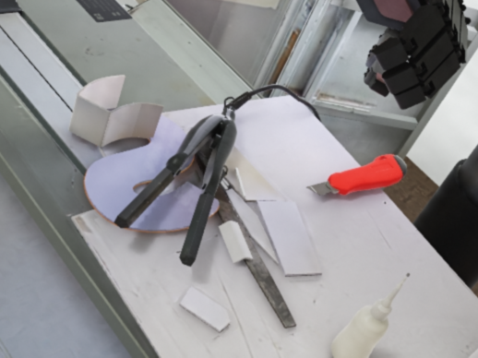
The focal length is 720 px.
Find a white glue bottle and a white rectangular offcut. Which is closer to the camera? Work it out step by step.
White glue bottle: at (371, 328), depth ≈ 69.9 cm
White rectangular offcut: at (304, 264), depth ≈ 81.2 cm
Depths: 69.9 < 81.2
Closer to the camera: white glue bottle
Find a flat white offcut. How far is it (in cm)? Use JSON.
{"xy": [252, 187], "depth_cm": 87.1}
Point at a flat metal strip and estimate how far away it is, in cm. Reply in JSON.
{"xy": [280, 306], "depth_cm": 75.0}
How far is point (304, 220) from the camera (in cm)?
87.4
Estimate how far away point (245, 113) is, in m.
0.99
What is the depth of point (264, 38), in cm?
195.3
